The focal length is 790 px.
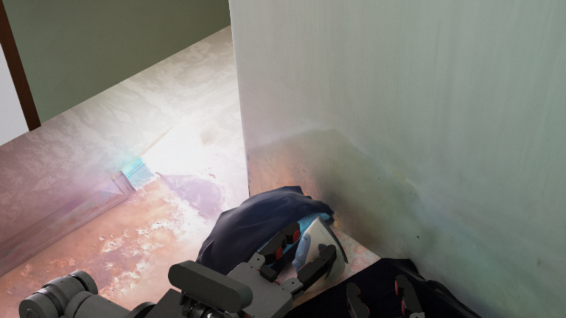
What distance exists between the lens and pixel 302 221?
91.98 inches

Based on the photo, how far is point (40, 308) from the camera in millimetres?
1628

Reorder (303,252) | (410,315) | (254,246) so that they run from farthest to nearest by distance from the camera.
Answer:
(254,246) > (303,252) > (410,315)

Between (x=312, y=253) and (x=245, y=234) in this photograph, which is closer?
(x=312, y=253)

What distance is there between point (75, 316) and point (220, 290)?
1.422 ft

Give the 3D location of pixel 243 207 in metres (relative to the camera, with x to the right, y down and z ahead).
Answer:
(-0.121, 0.150, 2.433)

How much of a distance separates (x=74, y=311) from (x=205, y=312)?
389 millimetres

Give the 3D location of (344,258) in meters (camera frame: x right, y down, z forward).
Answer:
(0.171, 0.277, 2.203)

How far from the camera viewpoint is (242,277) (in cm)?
202.0

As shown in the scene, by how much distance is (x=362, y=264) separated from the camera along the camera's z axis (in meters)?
2.289

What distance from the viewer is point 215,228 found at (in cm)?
242.7

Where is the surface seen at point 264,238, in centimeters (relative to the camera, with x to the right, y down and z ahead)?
(-5.4, 23.1, 228.9)

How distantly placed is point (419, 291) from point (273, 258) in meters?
0.431

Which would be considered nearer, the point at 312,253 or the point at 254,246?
the point at 312,253

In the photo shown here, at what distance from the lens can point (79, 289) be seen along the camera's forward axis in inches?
67.06

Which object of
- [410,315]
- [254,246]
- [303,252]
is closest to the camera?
[410,315]

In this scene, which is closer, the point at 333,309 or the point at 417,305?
the point at 417,305

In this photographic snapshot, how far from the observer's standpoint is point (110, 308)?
1.641 meters

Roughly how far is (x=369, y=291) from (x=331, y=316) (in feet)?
0.454

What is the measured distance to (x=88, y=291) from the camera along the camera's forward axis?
1.735 m

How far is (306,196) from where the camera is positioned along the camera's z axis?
8.083ft

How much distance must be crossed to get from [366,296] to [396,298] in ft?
0.272

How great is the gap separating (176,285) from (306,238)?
0.713m
